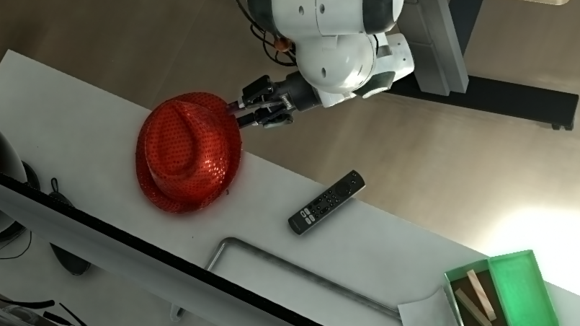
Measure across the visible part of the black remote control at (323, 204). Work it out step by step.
True size ~ 15.6 cm
Endpoints: (291, 229), (361, 176)
Size in the image = sqrt((361 - 291)**2 + (229 - 176)**2) = 88 px
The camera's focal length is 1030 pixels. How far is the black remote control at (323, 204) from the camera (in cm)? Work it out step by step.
Depth = focal length * true size / size in the image = 1030 * 15.6 / 88 = 182.6 cm
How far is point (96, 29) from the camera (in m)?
2.84
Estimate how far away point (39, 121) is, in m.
2.08
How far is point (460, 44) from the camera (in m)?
2.46
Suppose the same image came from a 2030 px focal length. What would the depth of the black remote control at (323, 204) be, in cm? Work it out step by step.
Depth = focal length * true size / size in the image = 2030 * 15.6 / 88 = 359.9 cm
